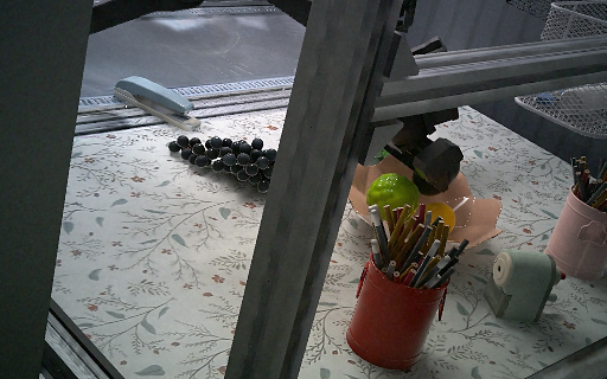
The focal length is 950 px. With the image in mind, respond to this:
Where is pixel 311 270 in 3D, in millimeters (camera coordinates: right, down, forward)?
(5, 57, 668)

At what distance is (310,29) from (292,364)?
254mm

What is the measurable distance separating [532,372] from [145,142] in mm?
674

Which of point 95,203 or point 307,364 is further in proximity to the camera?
point 95,203

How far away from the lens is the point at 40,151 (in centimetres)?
44.4

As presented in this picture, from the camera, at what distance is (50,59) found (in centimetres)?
42.3

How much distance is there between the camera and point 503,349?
1.20 m

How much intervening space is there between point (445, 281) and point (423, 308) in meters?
0.04

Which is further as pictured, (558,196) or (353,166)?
(558,196)

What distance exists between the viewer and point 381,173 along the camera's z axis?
146.9cm

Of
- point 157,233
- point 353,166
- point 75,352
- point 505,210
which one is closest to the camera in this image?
point 353,166

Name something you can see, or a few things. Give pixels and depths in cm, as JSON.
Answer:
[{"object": "pale green pencil sharpener", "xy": [516, 284], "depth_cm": 123.9}, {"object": "light blue stapler", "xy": [166, 108], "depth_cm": 157.4}, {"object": "black grapes", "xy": [250, 156], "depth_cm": 140.2}, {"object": "white mesh hanging basket", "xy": [545, 115], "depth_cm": 94.9}, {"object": "red pencil cup", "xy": [381, 329], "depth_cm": 108.6}]

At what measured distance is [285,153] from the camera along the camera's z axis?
61.9 cm

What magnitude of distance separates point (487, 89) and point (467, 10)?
1369 millimetres

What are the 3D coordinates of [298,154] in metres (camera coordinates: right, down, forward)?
(-0.004, -0.023, 0.624)

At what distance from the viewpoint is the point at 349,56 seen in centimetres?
59.3

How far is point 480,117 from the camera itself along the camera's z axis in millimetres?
1924

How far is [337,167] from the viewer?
2.068 feet
